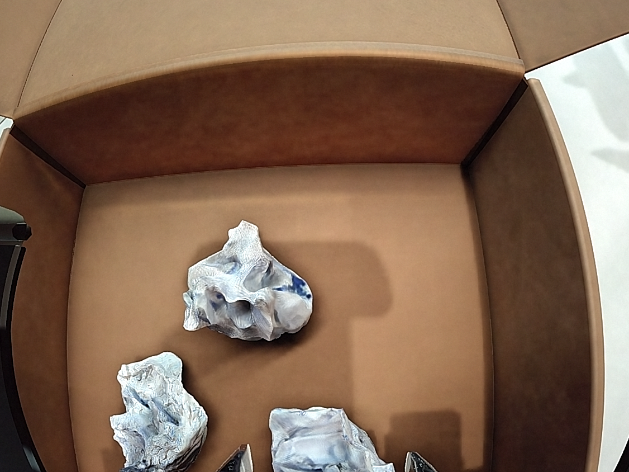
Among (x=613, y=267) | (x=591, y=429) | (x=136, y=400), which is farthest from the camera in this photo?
(x=613, y=267)

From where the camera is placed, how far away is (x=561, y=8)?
7.2 centimetres

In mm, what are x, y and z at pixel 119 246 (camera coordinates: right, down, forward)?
(-90, 5, 135)

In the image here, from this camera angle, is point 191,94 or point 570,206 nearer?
point 570,206

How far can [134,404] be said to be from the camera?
10.0cm

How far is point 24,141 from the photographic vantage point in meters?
0.099

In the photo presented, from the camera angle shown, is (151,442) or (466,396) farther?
(466,396)

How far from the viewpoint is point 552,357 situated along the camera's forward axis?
7.7 centimetres

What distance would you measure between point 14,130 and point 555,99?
27.9 centimetres

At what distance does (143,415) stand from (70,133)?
0.113 meters

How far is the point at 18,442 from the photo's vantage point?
8 millimetres

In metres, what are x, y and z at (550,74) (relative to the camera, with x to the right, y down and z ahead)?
(0.151, -0.105, 0.158)

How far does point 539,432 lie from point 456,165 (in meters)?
0.115

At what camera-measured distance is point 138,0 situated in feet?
0.307

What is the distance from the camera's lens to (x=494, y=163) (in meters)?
0.114

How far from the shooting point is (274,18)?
0.088 metres

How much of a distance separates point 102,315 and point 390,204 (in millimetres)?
137
